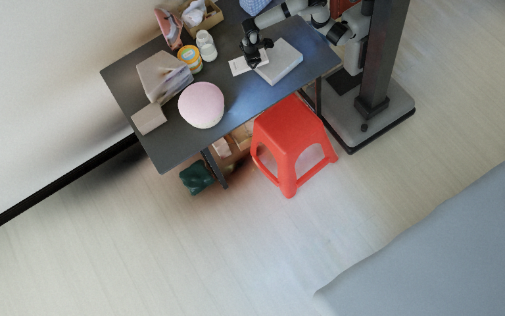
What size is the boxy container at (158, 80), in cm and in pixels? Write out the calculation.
Actual size ~ 22.5 cm
Edges: (144, 88), (186, 63)
Size in the image = sqrt((186 - 144)**2 + (88 - 63)**2) = 49 px
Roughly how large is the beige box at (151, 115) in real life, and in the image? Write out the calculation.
Actual size ~ 14.0 cm
Edges: (136, 126), (162, 109)
Size in the image = sqrt((162 - 136)**2 + (126 - 109)**2) = 31 px
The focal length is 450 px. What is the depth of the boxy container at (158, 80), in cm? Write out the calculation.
Distance = focal length * actual size / size in the image = 450 * 22.5 / 49 = 206.6 cm
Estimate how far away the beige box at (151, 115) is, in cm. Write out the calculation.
Distance = focal length * actual size / size in the image = 450 * 14.0 / 31 = 203.2 cm
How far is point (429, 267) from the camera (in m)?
1.925
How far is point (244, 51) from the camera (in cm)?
202.7
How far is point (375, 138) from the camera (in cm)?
264.5
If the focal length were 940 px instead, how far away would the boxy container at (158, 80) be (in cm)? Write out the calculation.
Distance = focal length * actual size / size in the image = 940 * 22.5 / 49 = 431.6 cm
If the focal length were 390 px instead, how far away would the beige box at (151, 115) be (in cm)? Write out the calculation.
Distance = focal length * actual size / size in the image = 390 * 14.0 / 31 = 176.1 cm
